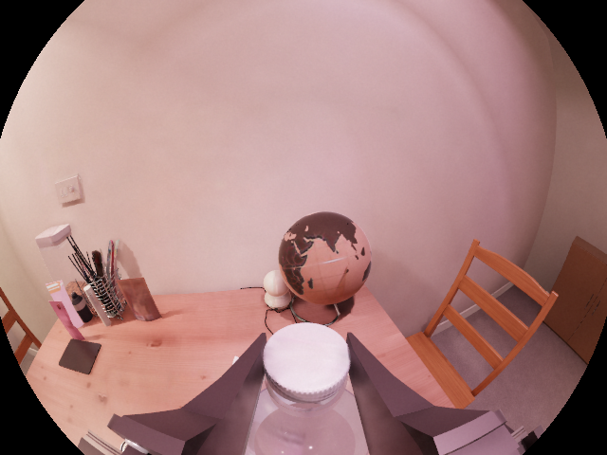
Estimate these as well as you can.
Input: Calculate the distance from the thin black slab located at <92, 348> to the brown packet located at <127, 286>. Answer in millimeters.
Output: Taking depth into account, the thin black slab located at <92, 348> and the brown packet located at <127, 286> are 248 mm apart.
Input: What's the z-distance of the brown packet located at <127, 286> from the camera in millimeters?
Output: The distance between the lens and the brown packet located at <127, 286> is 460 mm.
Input: Estimate depth: the point at <432, 191>. Answer in millimeters.
Output: The point at <432, 191> lies at roughly 738 mm from the camera.
Input: Say the depth of the point at <305, 335>. Answer in millimeters.
Output: In camera coordinates, the point at <305, 335> has a depth of 102 mm.
Input: Is the thin black slab located at <92, 348> nearer the camera than the wire pen basket located at <111, 314>, or is it the reverse?
Output: Between the wire pen basket located at <111, 314> and the thin black slab located at <92, 348>, the nearer to the camera turns out to be the thin black slab.
Input: The chair located at <434, 354> is how far from the camera in millimeters?
Output: The camera sees the chair located at <434, 354> at a depth of 692 mm.
Input: The point at <508, 262> is less than 340 mm from camera, true? Write 1 for yes and 0 for no.
Output: 0
